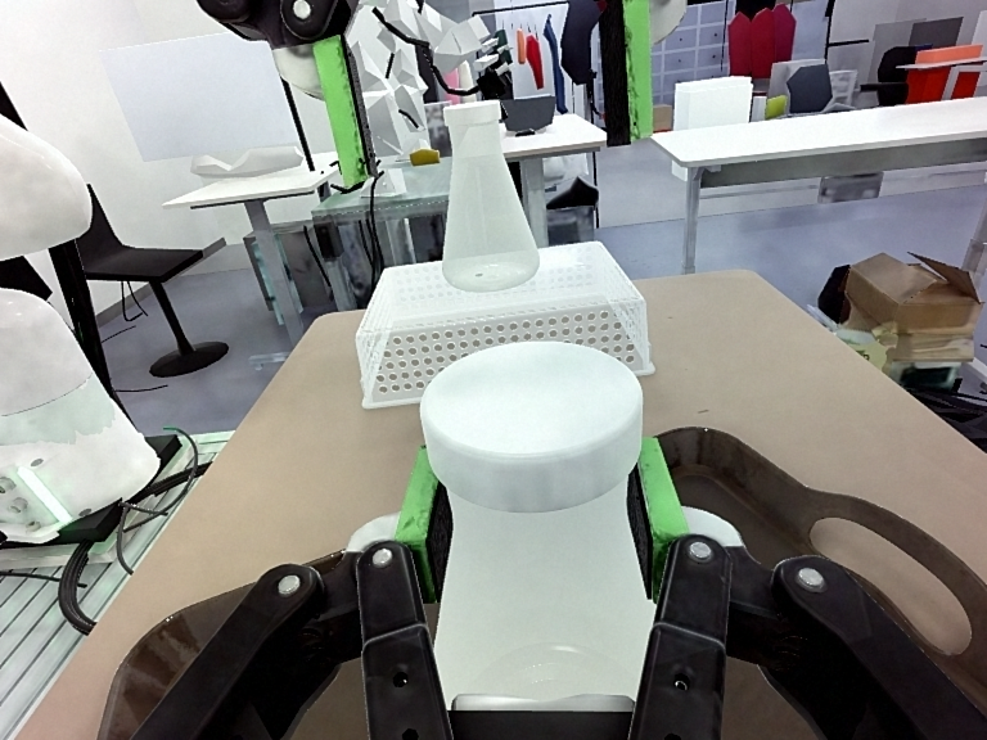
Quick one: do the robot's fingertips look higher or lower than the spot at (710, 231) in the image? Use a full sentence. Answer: In the image, the robot's fingertips appear lower than the spot at (710, 231).
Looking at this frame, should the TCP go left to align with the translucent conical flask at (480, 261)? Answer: yes
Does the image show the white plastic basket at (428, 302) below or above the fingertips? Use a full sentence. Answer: The white plastic basket at (428, 302) appears above the fingertips in the image.
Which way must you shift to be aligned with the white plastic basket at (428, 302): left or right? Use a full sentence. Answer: Aligning the TCP with the white plastic basket at (428, 302) requires a shift to the left.
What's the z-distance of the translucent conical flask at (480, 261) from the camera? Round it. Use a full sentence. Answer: The range from the camera to the translucent conical flask at (480, 261) is 20 inches.
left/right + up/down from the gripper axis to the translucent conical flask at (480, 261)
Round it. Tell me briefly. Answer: The gripper should go 2 inches left and 2 inches down.
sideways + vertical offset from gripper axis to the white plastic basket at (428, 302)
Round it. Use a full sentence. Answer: It's 4 inches left and 4 inches down in the gripper's frame.
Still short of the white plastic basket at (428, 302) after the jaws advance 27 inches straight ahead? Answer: no
